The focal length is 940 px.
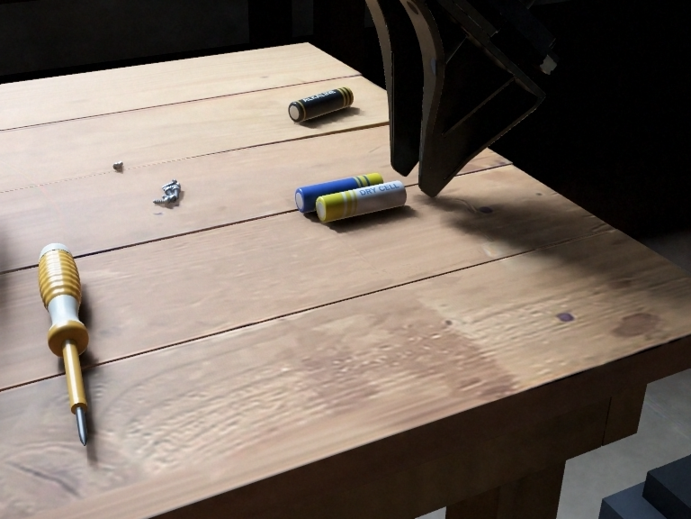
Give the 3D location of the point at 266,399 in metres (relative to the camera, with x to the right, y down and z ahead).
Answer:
(-0.031, 0.055, 0.372)

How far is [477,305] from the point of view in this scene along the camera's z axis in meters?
0.435

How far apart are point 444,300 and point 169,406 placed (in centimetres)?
14.0

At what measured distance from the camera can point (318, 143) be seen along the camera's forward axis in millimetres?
602

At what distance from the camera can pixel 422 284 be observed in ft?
1.479

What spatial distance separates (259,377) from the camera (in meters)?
0.384

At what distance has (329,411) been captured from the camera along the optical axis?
0.366 meters

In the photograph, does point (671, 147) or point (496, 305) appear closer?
point (496, 305)

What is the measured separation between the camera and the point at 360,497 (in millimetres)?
409

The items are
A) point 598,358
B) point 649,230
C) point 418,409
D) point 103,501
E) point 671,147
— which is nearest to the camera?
point 103,501

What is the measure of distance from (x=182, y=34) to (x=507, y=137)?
611 mm

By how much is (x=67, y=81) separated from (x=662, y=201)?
1.175m

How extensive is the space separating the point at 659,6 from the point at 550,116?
0.269 m

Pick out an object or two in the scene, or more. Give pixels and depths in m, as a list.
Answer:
- yellow screwdriver (54, 259): 0.429 m

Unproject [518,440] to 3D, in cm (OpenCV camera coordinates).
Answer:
(8.1, 8.5, 44.4)

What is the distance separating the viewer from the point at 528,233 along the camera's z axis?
0.498 meters

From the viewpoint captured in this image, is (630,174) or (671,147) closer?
(630,174)

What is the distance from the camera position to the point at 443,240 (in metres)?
0.490
